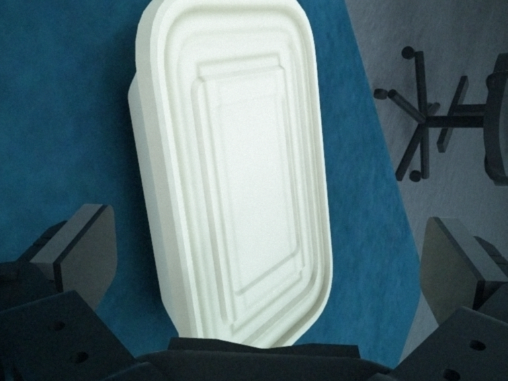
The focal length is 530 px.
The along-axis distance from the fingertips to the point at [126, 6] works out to 11.2 cm.
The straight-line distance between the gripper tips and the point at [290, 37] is 15.2 cm.
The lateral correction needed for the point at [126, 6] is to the left.
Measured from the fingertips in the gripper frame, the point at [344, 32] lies 5.5 cm right, 3.9 cm up and 29.7 cm forward.
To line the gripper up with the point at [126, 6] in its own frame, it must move 6.1 cm up.
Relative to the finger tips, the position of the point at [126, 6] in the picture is higher.
